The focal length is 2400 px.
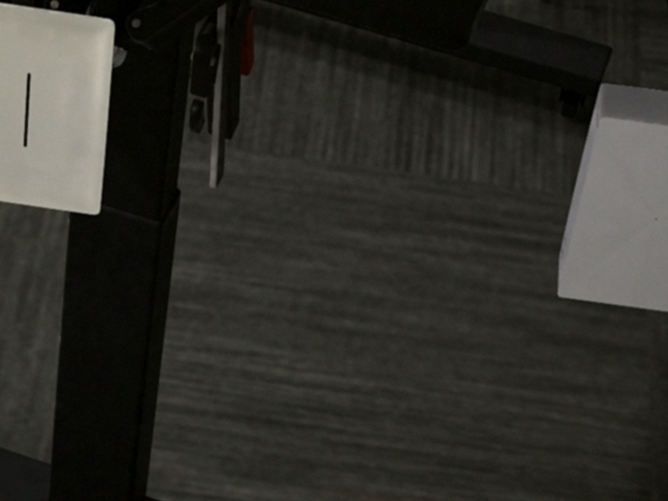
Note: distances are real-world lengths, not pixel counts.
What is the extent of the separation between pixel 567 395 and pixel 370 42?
60.0cm

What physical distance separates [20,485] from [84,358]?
8.97 inches

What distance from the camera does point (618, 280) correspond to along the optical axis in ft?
3.844

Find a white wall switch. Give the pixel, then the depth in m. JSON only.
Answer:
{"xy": [50, 108], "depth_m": 1.125}

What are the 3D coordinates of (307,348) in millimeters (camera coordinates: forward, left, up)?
(2541, 28, -103)

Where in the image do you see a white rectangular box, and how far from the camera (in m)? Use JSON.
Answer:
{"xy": [654, 176], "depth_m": 1.125}

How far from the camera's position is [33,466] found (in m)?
2.248

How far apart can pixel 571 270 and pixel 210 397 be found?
133.3cm

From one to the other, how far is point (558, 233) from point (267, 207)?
1.081 ft

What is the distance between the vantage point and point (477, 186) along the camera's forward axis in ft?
9.062

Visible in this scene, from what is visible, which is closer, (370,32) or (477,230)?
(477,230)

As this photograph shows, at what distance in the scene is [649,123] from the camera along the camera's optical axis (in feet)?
3.622

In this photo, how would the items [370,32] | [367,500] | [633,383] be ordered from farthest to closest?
1. [370,32]
2. [633,383]
3. [367,500]

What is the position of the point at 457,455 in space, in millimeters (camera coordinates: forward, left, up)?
(2457, -126, -209)

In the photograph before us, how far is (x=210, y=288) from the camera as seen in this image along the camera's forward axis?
101.87 inches

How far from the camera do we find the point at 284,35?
2.920 metres

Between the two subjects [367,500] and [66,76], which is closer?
[66,76]

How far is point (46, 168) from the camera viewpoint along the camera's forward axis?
1150mm

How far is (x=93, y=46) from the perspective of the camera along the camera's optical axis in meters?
1.097
